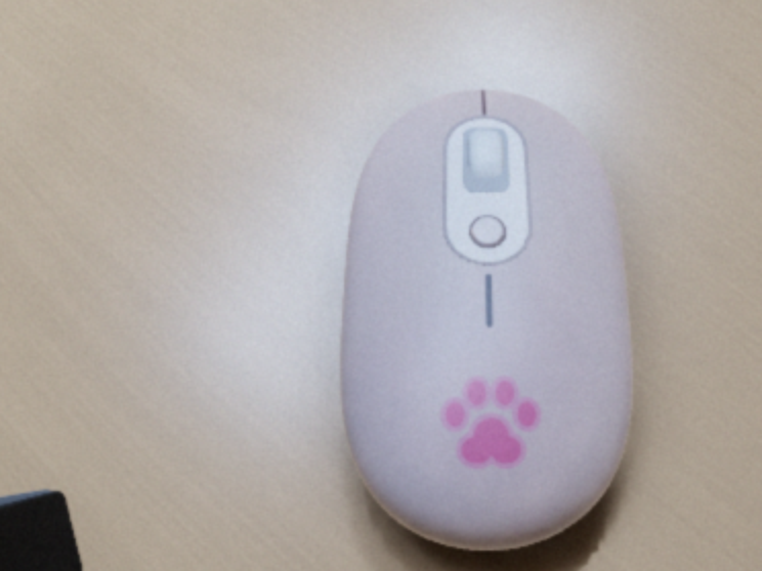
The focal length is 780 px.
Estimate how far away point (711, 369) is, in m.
0.176
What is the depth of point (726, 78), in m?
0.206
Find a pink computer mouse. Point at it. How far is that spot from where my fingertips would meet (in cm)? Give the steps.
Where the fingertips would meet: pixel (429, 554), depth ≈ 9.5 cm
Pink computer mouse: pixel (498, 187), depth ≈ 16.2 cm
Ahead = object depth - fingertip depth = 16.2 - 9.5 = 6.7 cm
Right of the fingertips ≈ 1.2 cm
Down from the fingertips ≈ -5.4 cm
Total distance = √(ahead² + right² + down²) = √(6.7² + 1.2² + (-5.4)²) = 8.7 cm
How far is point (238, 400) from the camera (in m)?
0.173
